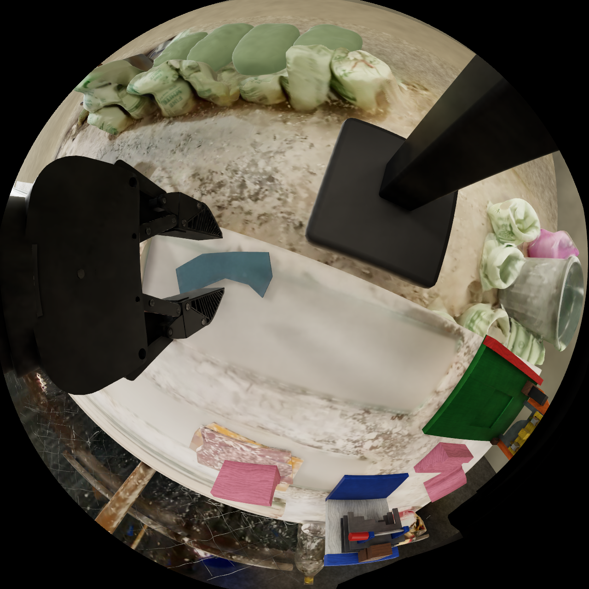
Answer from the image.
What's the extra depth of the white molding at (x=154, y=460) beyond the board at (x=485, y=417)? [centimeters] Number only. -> 6.7
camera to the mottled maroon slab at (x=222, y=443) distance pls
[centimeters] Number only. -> 24.8
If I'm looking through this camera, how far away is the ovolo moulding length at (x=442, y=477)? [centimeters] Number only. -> 23.0
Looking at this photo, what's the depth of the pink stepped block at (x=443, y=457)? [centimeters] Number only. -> 19.8
